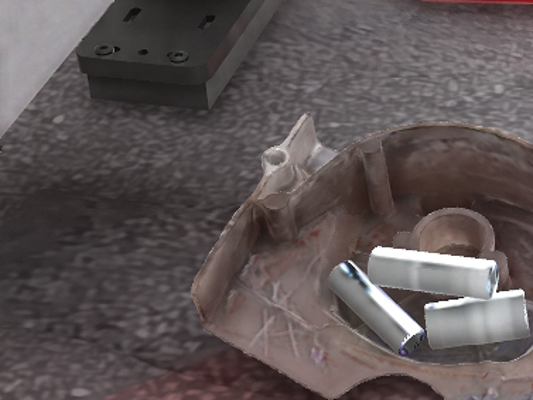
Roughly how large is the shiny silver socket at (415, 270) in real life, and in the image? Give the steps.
Physical size ≈ 5.2 cm
Opposite edges: (367, 265), (497, 281)
Size in pixels = sqrt((497 - 367)^2 + (281 - 265)^2) = 131 px
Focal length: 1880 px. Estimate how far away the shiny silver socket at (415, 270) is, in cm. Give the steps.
Depth = focal length * physical size / size in pixels = 1880 * 5.2 / 131 = 74.6 cm
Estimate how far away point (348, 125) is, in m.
0.913
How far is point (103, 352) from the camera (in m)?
0.772
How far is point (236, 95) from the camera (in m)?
0.940
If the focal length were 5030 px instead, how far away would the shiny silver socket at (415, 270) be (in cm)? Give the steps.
Depth = focal length * physical size / size in pixels = 5030 * 5.2 / 131 = 199.7 cm
